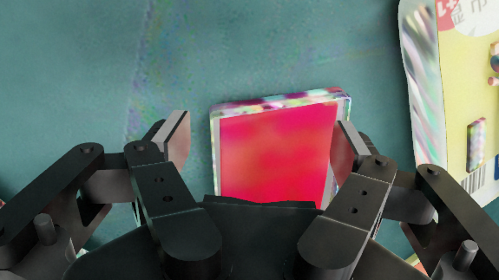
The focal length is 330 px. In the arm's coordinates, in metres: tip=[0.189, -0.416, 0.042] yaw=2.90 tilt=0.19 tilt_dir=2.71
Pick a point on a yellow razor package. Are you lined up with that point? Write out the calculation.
Yellow razor package: at (495, 98)
Where the gripper would land: (247, 99)
Gap right in the image ≈ 0.156 m
Gap up in the image ≈ 0.015 m
Image right, in the arm's axes = (cos(yaw), sin(yaw)) = (cos(2.90), sin(2.90)) = (-0.971, 0.239)
Image up, in the arm's axes = (-sin(yaw), cos(yaw)) = (-0.239, -0.971)
Move = gap right * image right + gap up * image up = 0.156 * (-0.971, 0.239) + 0.015 * (-0.239, -0.971) = (-0.155, 0.023) m
Target = tip + move = (0.189, -0.416) + (-0.155, 0.023) = (0.034, -0.393) m
Length of the move = sqrt((-0.155)^2 + 0.023^2) = 0.157 m
Lined up (within 0.02 m)? 0.157 >= 0.02, so no
